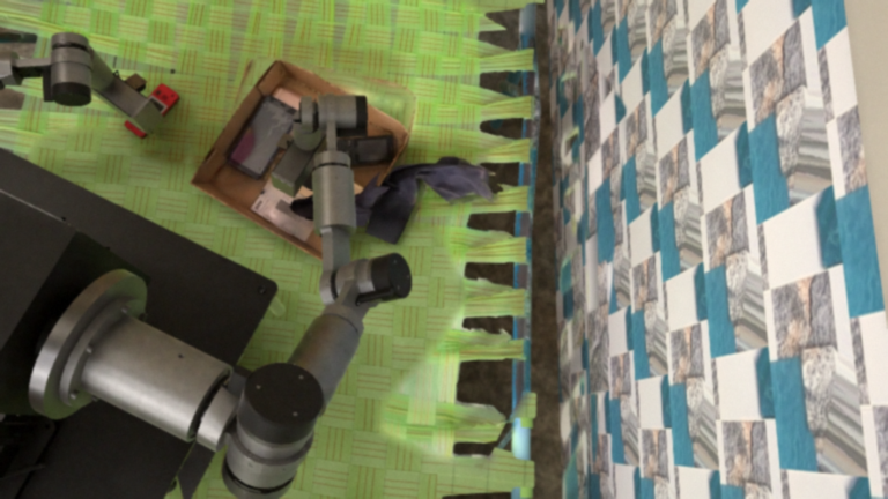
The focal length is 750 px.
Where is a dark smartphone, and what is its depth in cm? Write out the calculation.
Pixel: (261, 146)
Opposite edges: (241, 171), (284, 102)
Span in pixels = √((284 - 241)² + (171 - 102)²) = 81 px
Actual span ≈ 15.8 cm
Depth = focal length × actual span / span in pixels = 750 × 15.8 / 81 = 146.3 cm
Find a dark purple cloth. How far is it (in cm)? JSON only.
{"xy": [446, 174], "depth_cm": 141.8}
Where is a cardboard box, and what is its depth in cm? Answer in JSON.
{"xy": [224, 191], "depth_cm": 143.5}
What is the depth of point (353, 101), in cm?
111.1
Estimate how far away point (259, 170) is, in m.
1.44
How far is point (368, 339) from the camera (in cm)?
139.7
